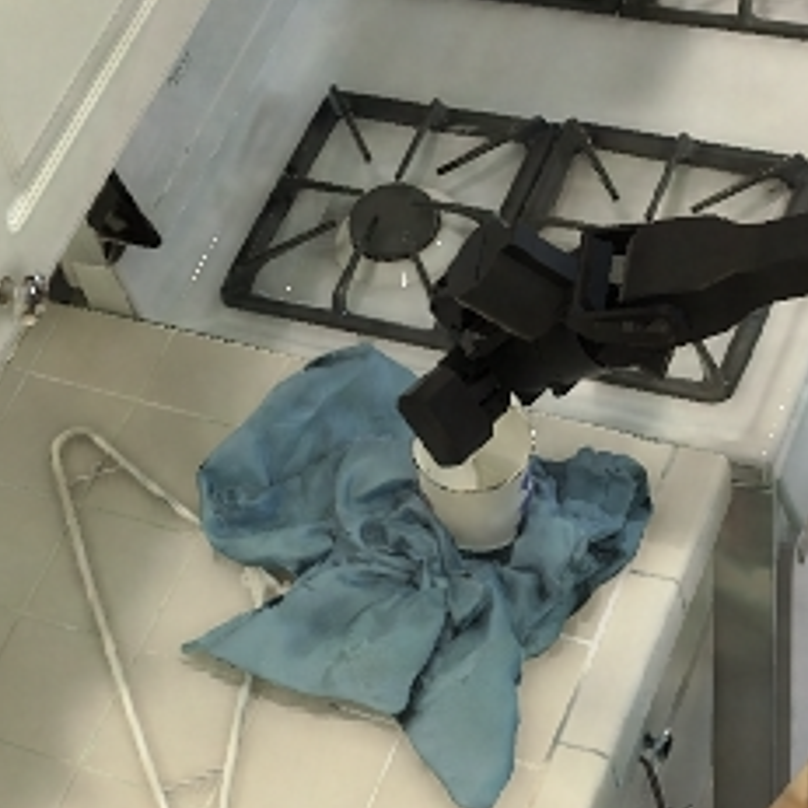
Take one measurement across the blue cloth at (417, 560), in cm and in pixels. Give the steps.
Real span ≈ 32.0 cm
Opposite edges: (214, 447), (559, 639)
Apparent span = √((559 − 214)² + (639 − 447)²) = 395 px
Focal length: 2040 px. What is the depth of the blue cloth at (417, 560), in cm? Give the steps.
Depth = focal length × real span / apparent span = 2040 × 32.0 / 395 = 165.3 cm
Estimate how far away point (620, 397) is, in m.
1.65
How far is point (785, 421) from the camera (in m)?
1.59
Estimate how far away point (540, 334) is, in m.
1.31
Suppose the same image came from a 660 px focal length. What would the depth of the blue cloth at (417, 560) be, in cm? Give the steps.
Depth = focal length × real span / apparent span = 660 × 32.0 / 395 = 53.5 cm
